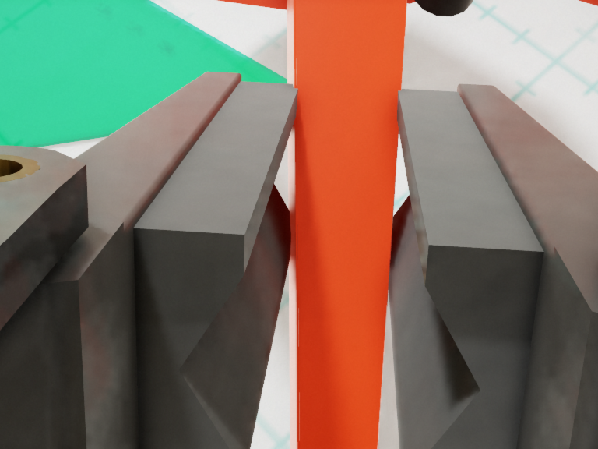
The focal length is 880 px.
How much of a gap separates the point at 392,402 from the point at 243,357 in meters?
0.090

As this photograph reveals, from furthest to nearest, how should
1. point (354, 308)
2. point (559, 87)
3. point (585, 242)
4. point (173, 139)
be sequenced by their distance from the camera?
1. point (559, 87)
2. point (354, 308)
3. point (173, 139)
4. point (585, 242)

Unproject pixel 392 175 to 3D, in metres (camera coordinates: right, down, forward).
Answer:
(0.011, -0.006, 0.104)

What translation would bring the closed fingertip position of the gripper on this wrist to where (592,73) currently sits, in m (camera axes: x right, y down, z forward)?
(0.058, -0.026, 0.077)

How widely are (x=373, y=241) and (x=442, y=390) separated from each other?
0.036 meters

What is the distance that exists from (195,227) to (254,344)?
0.075 ft

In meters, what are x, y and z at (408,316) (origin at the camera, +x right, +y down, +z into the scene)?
(0.011, 0.009, 0.085)

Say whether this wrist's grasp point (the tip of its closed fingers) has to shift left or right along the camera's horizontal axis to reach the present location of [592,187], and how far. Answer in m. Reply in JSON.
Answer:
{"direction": "right", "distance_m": 0.017}

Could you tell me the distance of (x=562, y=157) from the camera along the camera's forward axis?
0.252 feet

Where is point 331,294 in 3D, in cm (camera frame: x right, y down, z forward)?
(0.4, 0.8, 9.9)

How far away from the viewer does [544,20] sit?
7.73 inches

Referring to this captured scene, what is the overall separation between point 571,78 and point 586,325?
0.153 m

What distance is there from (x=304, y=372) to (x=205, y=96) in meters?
0.032

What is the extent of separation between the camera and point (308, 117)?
0.349 feet

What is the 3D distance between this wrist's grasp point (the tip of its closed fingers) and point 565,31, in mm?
105

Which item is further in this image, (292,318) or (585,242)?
(292,318)

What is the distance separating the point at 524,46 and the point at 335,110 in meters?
0.101

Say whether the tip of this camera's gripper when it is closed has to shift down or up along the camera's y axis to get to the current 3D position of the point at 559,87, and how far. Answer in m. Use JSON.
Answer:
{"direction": "up", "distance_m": 0.023}

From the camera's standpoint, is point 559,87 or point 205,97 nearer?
point 205,97

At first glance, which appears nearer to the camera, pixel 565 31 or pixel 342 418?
pixel 342 418

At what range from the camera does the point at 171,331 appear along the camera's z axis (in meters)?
0.061

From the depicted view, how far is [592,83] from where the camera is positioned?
0.188 meters

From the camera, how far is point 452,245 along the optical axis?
0.058 m

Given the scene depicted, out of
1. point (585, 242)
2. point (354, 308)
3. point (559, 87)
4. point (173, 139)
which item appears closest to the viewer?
point (585, 242)

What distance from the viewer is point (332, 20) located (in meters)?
0.111

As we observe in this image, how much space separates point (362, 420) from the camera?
3.70 inches

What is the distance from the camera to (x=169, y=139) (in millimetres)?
78
